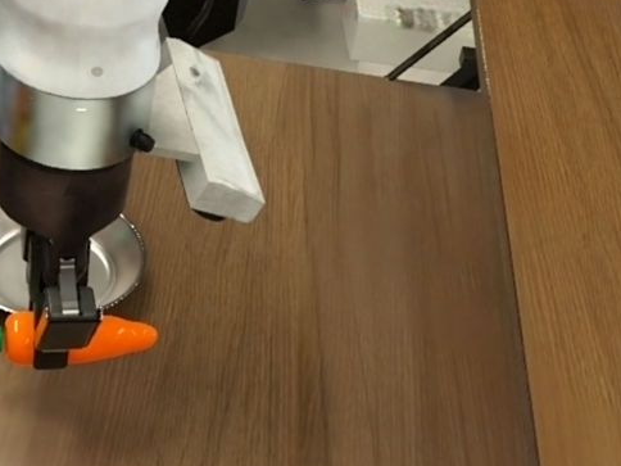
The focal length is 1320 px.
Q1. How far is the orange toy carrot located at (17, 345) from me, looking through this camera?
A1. ~81.5 centimeters.

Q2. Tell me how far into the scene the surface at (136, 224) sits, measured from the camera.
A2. ~101.9 centimeters.

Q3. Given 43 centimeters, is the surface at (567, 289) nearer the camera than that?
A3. No.

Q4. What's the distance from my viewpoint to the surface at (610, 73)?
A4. ~105.4 centimeters.

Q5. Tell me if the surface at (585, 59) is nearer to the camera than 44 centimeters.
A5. No.

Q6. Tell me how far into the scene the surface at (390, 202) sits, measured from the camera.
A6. ~109.3 centimeters.

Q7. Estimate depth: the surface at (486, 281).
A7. ~103.7 centimeters.

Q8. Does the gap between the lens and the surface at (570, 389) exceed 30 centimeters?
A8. Yes.

